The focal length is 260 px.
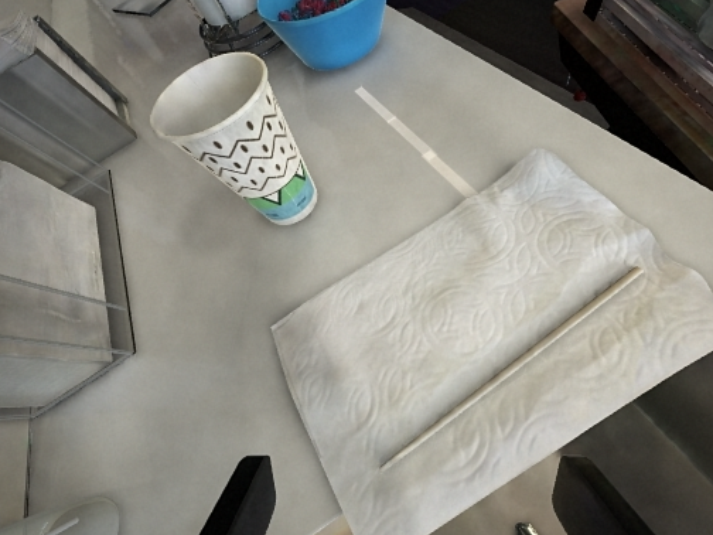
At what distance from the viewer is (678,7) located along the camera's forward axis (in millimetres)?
399

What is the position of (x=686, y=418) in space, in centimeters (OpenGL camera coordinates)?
(30.1, -13.7, -20.3)

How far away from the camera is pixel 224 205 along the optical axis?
32.4cm

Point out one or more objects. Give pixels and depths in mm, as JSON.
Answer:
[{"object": "paper towel", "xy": [460, 303], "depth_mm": 191}, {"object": "white patterned paper cup", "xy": [222, 130], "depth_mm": 181}, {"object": "napkin holder", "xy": [70, 112], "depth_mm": 394}, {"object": "wooden chopstick", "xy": [476, 398], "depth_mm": 161}, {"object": "blue bowl", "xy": [351, 27], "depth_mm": 327}]

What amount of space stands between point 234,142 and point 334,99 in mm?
215

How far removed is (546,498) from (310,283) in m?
0.335

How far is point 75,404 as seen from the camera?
264mm

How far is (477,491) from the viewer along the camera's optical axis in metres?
0.143

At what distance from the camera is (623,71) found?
0.400m

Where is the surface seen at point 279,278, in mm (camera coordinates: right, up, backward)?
(-70, -12, -258)

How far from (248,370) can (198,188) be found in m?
0.243

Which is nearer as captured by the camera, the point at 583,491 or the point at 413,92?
the point at 583,491

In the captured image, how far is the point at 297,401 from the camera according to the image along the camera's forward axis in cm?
19.5

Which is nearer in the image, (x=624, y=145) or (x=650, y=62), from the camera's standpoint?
(x=624, y=145)

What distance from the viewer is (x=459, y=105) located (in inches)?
11.31

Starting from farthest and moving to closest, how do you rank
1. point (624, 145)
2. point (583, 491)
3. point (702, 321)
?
point (624, 145)
point (702, 321)
point (583, 491)

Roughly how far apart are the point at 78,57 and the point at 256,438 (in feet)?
1.961

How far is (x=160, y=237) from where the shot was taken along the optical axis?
1.090ft
